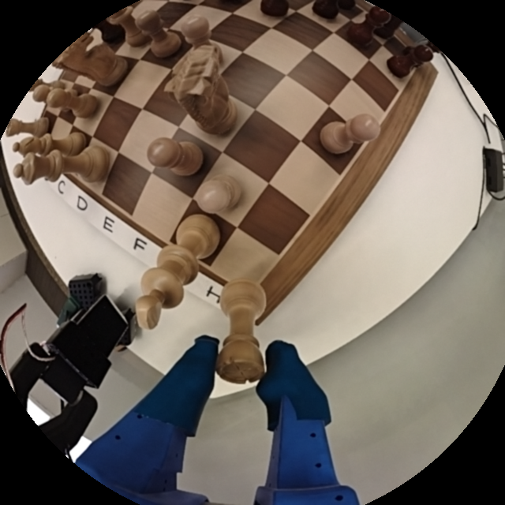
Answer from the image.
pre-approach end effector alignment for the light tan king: 4.0 cm left; 3.1 cm up
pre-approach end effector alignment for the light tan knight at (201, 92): 2.0 cm left; 10.0 cm up
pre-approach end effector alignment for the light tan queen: 12.7 cm left; 9.0 cm up
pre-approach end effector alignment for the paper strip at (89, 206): 15.1 cm left; 5.6 cm up
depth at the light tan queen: 9.6 cm
